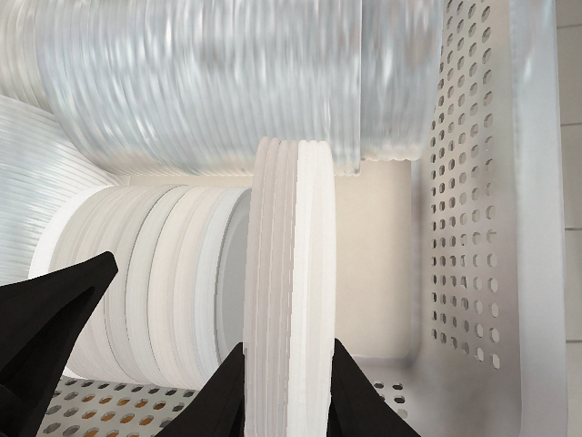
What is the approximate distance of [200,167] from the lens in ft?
0.758

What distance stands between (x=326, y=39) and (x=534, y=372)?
0.170 meters

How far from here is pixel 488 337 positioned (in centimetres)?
17.6

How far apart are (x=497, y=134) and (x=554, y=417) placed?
126mm

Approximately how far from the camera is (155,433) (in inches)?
7.96

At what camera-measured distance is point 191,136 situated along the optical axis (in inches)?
8.08

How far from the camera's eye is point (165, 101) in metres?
0.193

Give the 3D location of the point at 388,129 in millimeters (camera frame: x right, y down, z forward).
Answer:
(53, -48, 199)

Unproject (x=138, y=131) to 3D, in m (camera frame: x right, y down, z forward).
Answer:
(-0.084, -0.048, 0.207)

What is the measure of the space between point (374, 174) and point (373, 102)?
0.103 meters

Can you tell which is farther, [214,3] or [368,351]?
[368,351]

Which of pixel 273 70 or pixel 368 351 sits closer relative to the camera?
pixel 273 70

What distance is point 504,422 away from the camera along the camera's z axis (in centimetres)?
15.9

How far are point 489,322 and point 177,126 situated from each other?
188 mm

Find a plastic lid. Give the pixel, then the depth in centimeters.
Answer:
(249,336), 9.7 centimeters

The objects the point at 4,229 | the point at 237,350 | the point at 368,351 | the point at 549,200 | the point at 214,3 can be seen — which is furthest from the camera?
the point at 368,351

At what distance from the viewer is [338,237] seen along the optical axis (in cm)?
28.5

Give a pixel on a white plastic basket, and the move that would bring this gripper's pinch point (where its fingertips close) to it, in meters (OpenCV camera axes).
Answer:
[443,377], offset (0.092, 0.054, 0.108)

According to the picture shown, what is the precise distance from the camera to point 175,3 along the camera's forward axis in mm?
182
